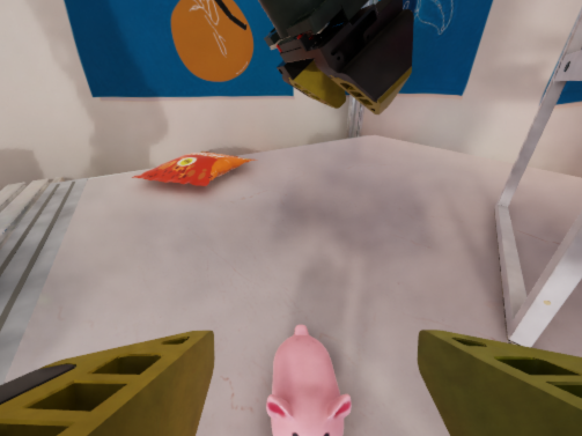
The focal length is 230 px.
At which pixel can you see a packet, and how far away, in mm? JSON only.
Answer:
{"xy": [206, 163], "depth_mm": 359}

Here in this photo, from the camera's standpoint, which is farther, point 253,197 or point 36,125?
point 36,125

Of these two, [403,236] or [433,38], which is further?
[433,38]

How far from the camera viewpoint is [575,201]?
1.063ft

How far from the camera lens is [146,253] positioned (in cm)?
21.9

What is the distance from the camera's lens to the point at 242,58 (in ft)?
1.601

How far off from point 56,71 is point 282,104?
447mm

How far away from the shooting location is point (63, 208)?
0.969ft

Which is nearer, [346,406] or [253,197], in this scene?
[346,406]

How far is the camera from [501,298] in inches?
7.26

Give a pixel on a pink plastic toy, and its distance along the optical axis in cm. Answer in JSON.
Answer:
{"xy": [302, 391], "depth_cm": 10.5}

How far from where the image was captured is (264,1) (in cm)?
15.0

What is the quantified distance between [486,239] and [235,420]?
0.268 m

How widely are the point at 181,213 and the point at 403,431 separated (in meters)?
0.270

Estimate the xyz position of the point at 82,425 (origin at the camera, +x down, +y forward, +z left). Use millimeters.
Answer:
(28, 34, 29)

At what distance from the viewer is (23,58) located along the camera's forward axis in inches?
12.53

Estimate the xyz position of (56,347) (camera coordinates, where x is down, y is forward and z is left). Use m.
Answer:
(0.076, 0.145, 0.143)

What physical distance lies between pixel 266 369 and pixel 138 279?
12.8cm

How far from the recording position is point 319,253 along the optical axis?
0.224 metres
